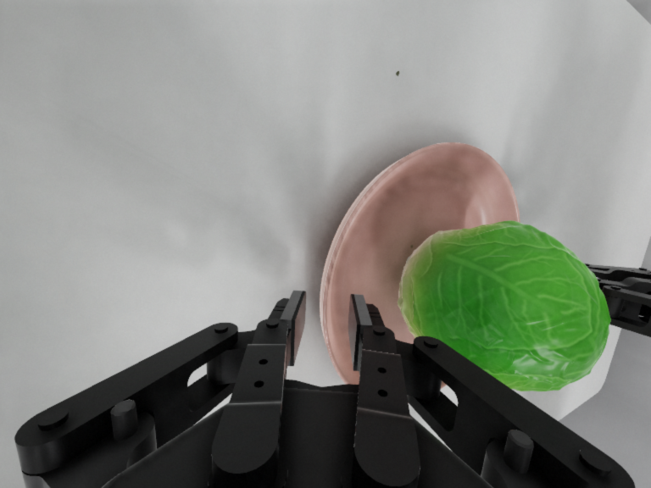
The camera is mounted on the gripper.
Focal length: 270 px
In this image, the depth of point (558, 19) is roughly 24.8 centimeters.
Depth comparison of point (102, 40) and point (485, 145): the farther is point (485, 145).
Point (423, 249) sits 17.3 centimeters from the camera.
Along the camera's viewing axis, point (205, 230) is 14.8 centimeters out.
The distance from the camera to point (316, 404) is 7.2 centimeters.
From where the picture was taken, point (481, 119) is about 23.0 centimeters away.
